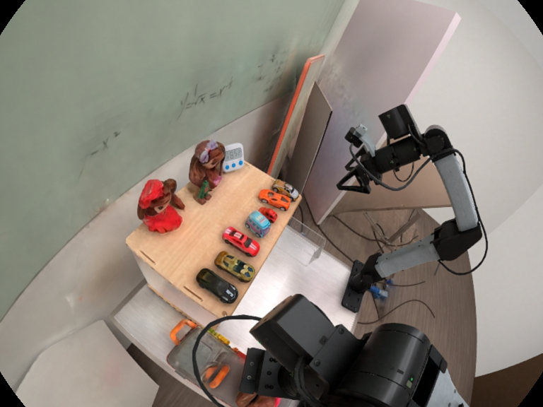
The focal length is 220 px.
Measured from the camera, the spot at pixel [427, 246] is 44.3 cm away.
The range from the camera to the red toy car near [240, 244] is 36.2 cm.
The estimated depth of the black toy car near [219, 291] from the camera is 29.8 cm.
